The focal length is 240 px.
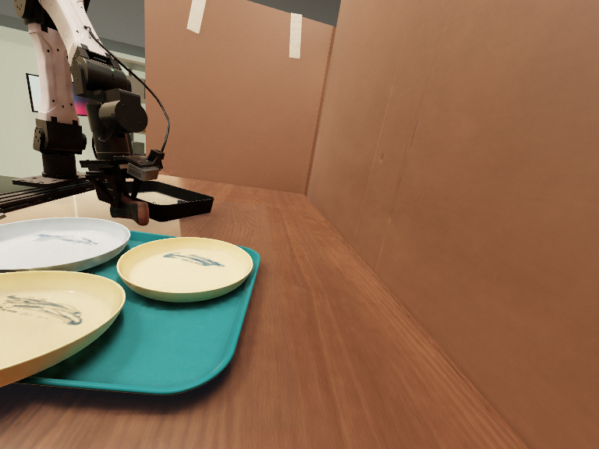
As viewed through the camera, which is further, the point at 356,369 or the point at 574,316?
the point at 356,369

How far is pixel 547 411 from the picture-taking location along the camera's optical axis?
0.200 meters

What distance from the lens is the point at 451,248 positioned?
1.037 ft

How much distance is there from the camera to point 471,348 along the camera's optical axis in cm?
27.2

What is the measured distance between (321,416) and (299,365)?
0.170ft

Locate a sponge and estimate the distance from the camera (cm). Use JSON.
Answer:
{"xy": [129, 209], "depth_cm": 52.8}

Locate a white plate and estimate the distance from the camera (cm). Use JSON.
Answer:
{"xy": [102, 235], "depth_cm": 42.7}

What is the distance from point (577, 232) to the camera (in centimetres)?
19.5

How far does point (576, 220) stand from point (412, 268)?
20.8 cm

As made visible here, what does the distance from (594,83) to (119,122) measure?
61.1cm

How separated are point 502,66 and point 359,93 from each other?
0.483 meters

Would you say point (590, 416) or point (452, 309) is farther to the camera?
point (452, 309)

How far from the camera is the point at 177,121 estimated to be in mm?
1128

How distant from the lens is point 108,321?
219 millimetres

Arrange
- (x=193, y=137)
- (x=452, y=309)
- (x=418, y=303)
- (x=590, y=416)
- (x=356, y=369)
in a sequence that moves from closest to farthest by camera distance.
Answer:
1. (x=590, y=416)
2. (x=356, y=369)
3. (x=452, y=309)
4. (x=418, y=303)
5. (x=193, y=137)

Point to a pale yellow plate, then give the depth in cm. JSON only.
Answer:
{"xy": [153, 274], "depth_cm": 34.7}

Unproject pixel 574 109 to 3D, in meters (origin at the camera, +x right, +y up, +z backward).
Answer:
(0.232, 0.097, -0.206)

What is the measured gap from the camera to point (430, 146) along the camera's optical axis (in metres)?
0.380

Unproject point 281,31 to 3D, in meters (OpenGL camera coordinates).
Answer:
(-0.082, 0.866, -1.094)

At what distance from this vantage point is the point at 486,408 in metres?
0.241
